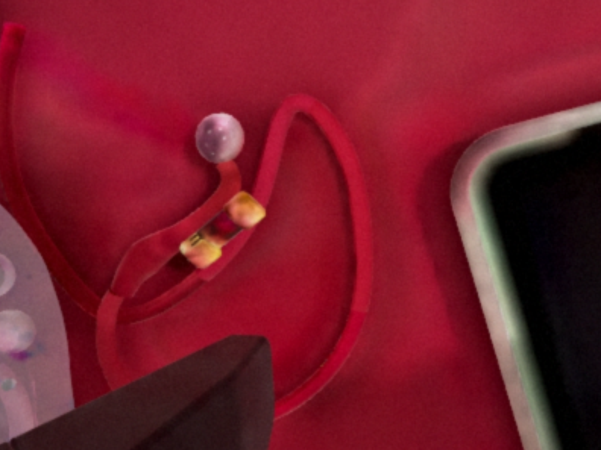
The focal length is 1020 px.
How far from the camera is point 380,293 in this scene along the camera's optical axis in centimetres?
18.2

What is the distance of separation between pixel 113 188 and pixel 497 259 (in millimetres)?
69

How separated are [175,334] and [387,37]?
67 millimetres

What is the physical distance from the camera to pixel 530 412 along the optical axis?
0.559ft

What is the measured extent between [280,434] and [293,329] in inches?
0.85

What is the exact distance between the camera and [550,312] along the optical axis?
0.542 feet

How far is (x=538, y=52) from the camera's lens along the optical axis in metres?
0.165

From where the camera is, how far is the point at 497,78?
16.8 centimetres

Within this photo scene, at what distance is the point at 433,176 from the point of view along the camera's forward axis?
6.87 inches

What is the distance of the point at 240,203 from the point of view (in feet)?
0.554

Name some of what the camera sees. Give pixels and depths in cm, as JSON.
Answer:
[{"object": "red cord", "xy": [214, 240], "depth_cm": 17.1}]

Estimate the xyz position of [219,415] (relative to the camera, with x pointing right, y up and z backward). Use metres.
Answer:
(-0.007, -0.017, -0.093)

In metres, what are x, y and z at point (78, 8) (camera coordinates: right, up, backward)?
(-0.036, 0.036, -0.179)

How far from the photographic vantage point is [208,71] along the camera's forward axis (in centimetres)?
17.8

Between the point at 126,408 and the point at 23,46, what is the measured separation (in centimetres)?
11.0
